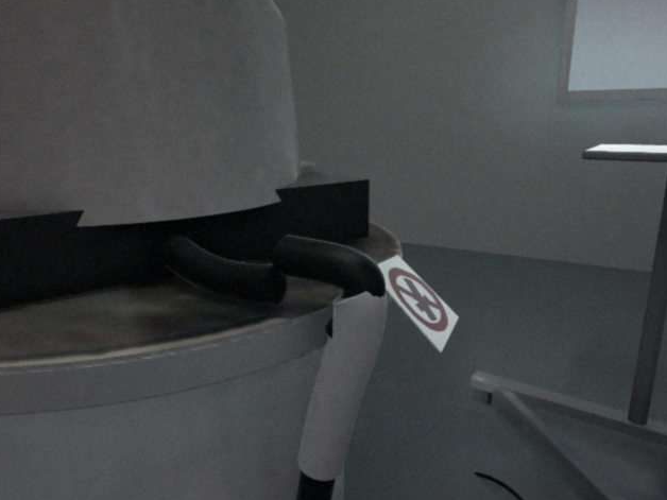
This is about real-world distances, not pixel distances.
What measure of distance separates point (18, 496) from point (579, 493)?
119.6 cm

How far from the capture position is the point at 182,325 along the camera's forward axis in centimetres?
13.9

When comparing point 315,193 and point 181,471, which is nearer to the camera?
point 181,471

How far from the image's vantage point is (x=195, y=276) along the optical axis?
15.8 cm

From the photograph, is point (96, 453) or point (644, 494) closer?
point (96, 453)

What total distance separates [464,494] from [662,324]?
0.577 metres

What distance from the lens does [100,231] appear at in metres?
0.162

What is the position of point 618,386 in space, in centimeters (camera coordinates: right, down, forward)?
(85.2, 40.9, 148.3)

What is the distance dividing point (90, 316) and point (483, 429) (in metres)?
1.312

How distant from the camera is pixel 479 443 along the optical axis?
123.6 centimetres

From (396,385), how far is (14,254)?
4.727ft

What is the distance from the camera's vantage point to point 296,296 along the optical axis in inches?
6.34

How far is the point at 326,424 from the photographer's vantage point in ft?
0.485

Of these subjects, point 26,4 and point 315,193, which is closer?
point 26,4

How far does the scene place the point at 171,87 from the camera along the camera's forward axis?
166 millimetres

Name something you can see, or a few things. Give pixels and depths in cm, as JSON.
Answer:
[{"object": "stand", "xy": [657, 154], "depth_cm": 94.0}]

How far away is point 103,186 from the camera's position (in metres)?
0.159

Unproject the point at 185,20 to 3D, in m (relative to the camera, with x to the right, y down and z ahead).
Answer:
(-0.050, -0.077, 0.167)
